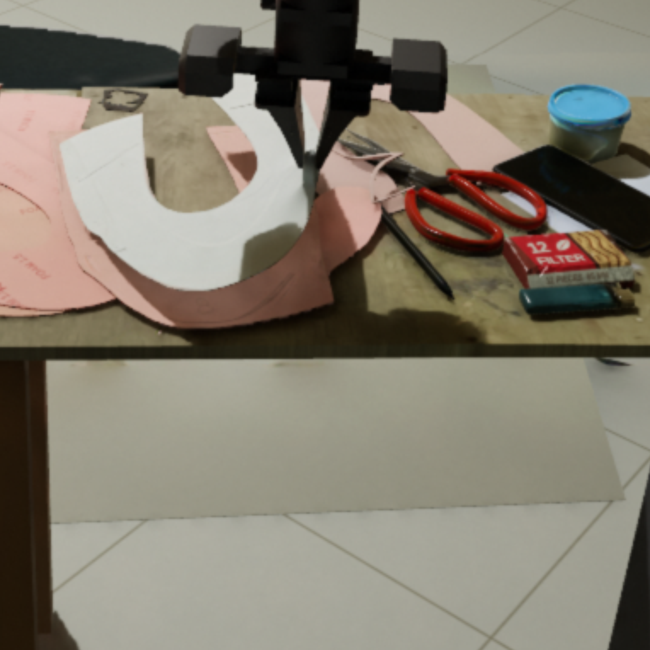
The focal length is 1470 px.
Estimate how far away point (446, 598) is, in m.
1.662
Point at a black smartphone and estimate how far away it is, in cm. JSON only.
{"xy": [616, 215], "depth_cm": 121.4}
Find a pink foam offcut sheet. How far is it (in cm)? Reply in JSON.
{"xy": [31, 279], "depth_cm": 108.8}
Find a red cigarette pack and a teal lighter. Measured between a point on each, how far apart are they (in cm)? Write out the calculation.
Red cigarette pack: pixel (545, 250), depth ≈ 114.0 cm
Teal lighter: pixel (601, 293), depth ≈ 110.4 cm
Gap across the image ≈ 4.7 cm
Depth gap = 114.0 − 110.4 = 3.6 cm
Straight-line distance = √(gap across the image² + depth gap²) = √(4.7² + 3.6²) = 5.9 cm
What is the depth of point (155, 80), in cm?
255.4
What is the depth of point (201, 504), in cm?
176.9
